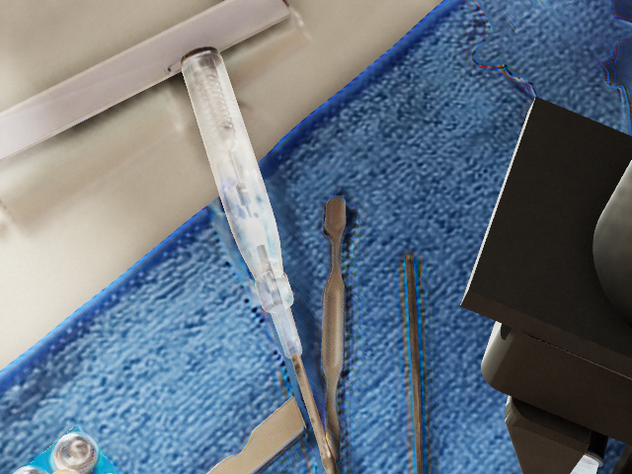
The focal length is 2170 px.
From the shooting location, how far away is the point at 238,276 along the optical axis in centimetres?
62.7

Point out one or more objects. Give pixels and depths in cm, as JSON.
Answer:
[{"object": "thin pick", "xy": [418, 409], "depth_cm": 60.7}, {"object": "white strip", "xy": [39, 111], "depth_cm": 64.1}, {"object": "flat beige strip", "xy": [261, 447], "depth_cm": 60.4}, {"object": "clear tester screwdriver", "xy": [217, 136], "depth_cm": 62.9}]

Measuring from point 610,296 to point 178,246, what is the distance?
18.6cm

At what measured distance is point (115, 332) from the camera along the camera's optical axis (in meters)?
0.620

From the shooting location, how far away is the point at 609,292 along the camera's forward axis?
476mm

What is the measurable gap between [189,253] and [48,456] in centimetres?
7.2

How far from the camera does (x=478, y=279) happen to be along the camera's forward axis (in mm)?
471

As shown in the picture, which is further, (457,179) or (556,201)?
(457,179)

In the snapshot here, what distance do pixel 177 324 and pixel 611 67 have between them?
0.498ft

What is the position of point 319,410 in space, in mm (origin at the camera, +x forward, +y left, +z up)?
(610, -1, -49)

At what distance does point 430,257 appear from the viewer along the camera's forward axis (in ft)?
2.054

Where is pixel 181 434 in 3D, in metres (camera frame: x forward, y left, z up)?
(0.608, 0.038, -0.055)

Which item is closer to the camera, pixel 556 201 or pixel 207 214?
pixel 556 201

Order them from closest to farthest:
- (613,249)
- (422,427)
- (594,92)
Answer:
(613,249)
(422,427)
(594,92)

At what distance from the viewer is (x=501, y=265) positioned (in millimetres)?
476

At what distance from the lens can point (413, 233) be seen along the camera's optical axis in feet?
2.061

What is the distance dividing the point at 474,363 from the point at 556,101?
0.283 feet

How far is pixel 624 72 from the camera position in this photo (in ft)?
2.130
